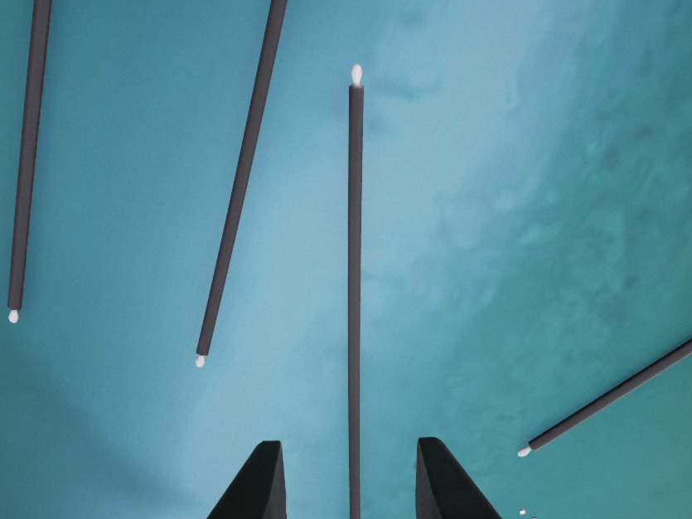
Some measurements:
Tell me the distance from the camera to point x=16, y=206.

115 mm.

How far away does point x=30, y=129 sit from the point where this was shot?

109 mm.

Tell me how far into the scene the thin dark rod at pixel x=353, y=298 sits, measured from the camera.

124 mm.

Please report the distance between the lens and point x=35, y=125.

108 mm.

how far is it the thin dark rod at pixel x=353, y=298 to point x=653, y=363

55 mm.

Is point x=653, y=363 nearer to the point the photo was taken from than point x=32, y=82?

No.

Report the depth value at point x=253, y=95.

107 mm.

